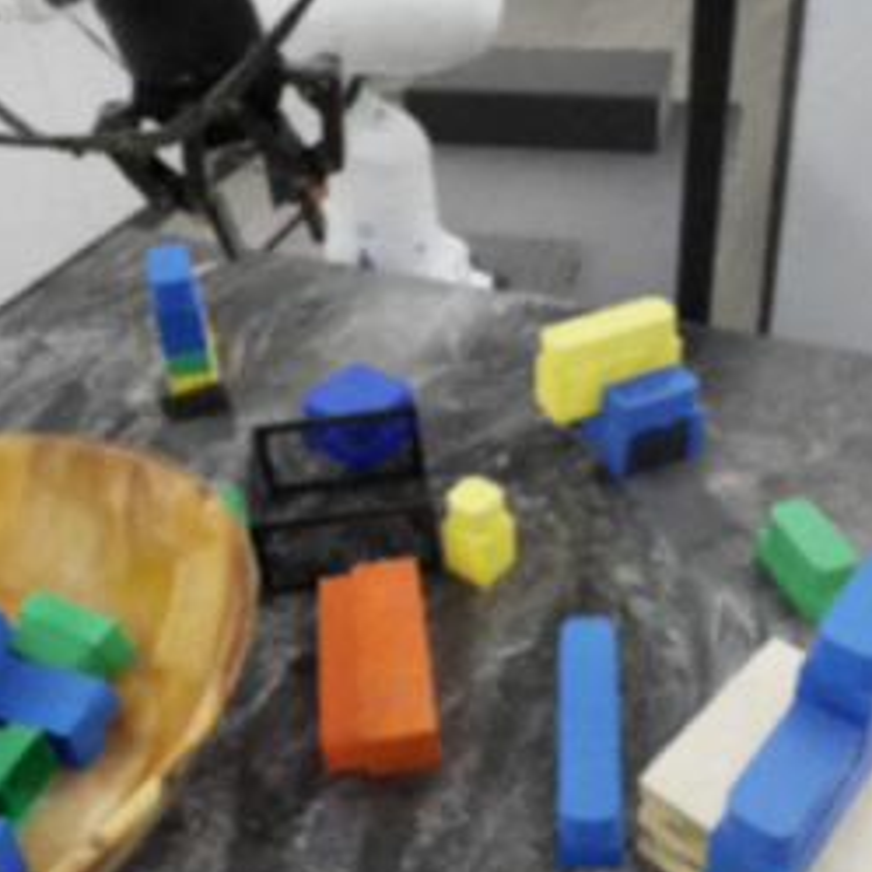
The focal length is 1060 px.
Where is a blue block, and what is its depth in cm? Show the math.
Location: (180, 288)
Edge pixels: (165, 245), (186, 353)
Size in the image = sqrt((186 - 165)^2 + (353 - 245)^2) = 110 px
Real size: about 8.0 cm
Distance = focal length * real size / size in the image = 1060 * 8.0 / 110 = 77.1 cm
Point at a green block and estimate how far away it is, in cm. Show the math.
Location: (99, 656)
Edge pixels: (17, 620), (135, 650)
Size in the image = sqrt((135 - 17)^2 + (650 - 620)^2) = 122 px
Real size: about 6.8 cm
Distance = focal length * real size / size in the image = 1060 * 6.8 / 122 = 59.1 cm
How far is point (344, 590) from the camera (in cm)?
61.1
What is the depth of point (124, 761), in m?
0.557
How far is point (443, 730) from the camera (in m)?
0.568
